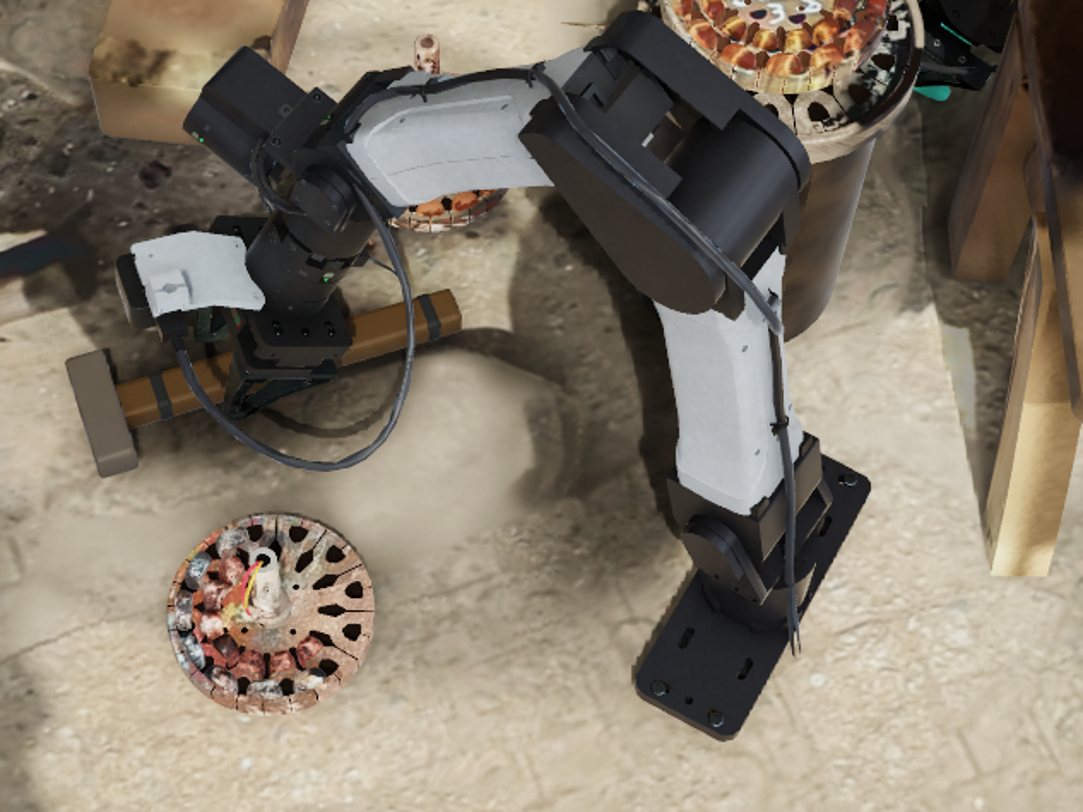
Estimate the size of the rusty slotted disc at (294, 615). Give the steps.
Physical size ≈ 12.7 cm
Opposite edges: (165, 615), (374, 615)
Size in pixels = 374 - 165 = 209 px
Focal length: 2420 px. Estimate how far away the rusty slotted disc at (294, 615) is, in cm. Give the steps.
Depth = focal length × physical size / size in pixels = 2420 × 12.7 / 209 = 147.1 cm
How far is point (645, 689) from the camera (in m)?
1.451
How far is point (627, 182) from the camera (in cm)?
115.0
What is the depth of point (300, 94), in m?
1.400
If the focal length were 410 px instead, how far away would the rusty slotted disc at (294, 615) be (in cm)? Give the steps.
Depth = focal length × physical size / size in pixels = 410 × 12.7 / 209 = 24.9 cm
